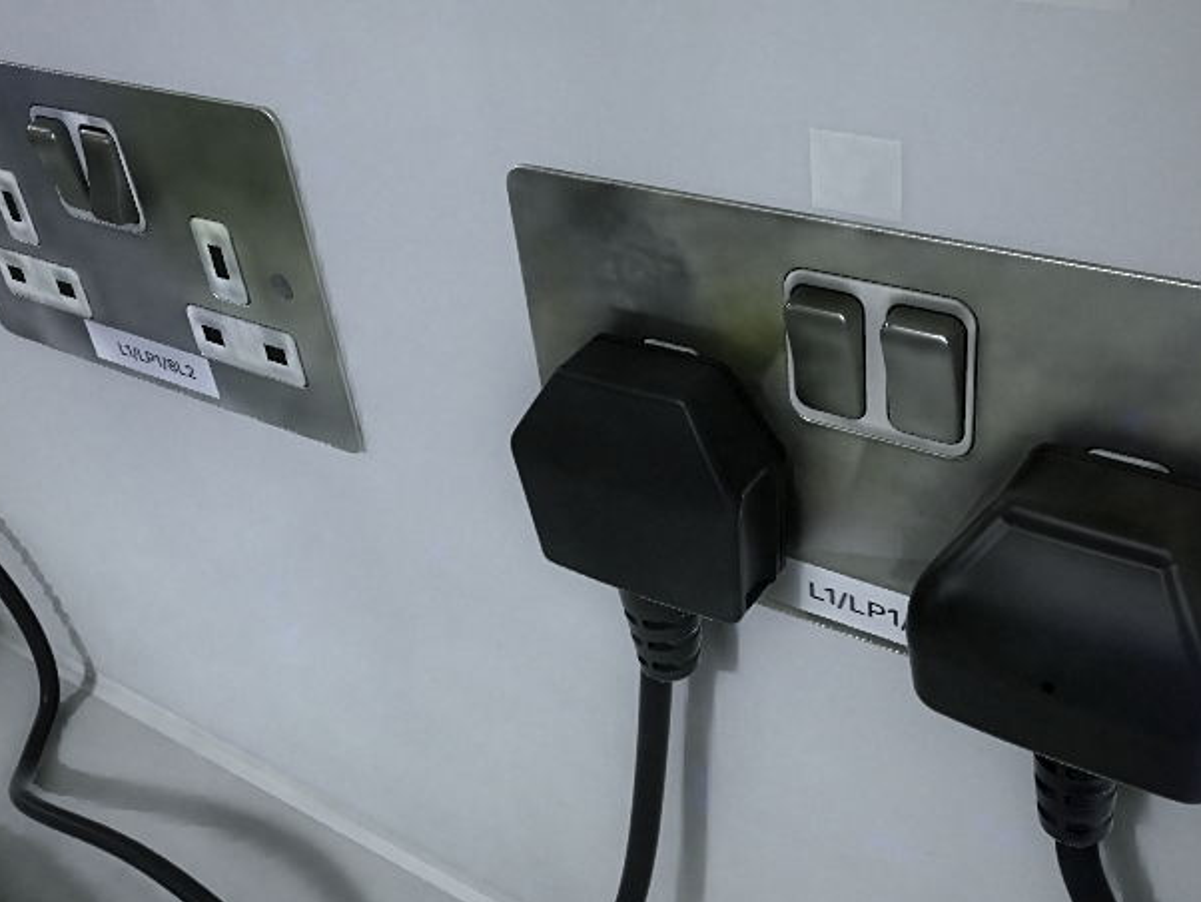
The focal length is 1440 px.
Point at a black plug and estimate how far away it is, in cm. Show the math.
Location: (613, 426)
Edges: (556, 369), (755, 600)
Span in the image = √((755 - 556)² + (600 - 369)²) = 305 px
True span ≈ 5.6 cm
Distance = focal length × true span / span in the image = 1440 × 5.6 / 305 = 26.4 cm
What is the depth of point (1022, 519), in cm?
20.9
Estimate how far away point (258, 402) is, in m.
0.354
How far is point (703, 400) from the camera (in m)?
0.245
